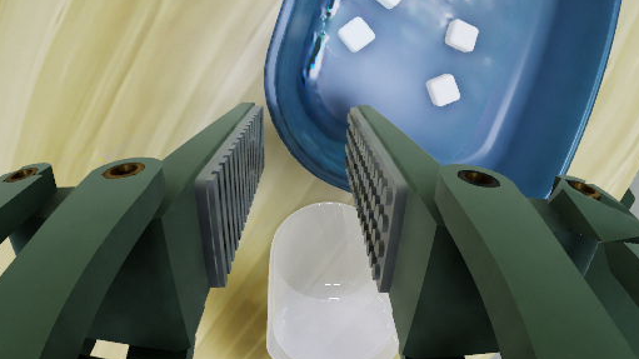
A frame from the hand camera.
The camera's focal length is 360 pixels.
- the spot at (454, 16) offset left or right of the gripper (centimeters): right by 9.0
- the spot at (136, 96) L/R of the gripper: left
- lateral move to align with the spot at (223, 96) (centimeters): left by 5.2
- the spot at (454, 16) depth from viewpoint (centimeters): 17.8
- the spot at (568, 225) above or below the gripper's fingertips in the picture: below
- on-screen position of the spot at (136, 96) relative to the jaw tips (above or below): above
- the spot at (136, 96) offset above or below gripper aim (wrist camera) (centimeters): up by 0.3
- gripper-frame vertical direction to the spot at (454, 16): up
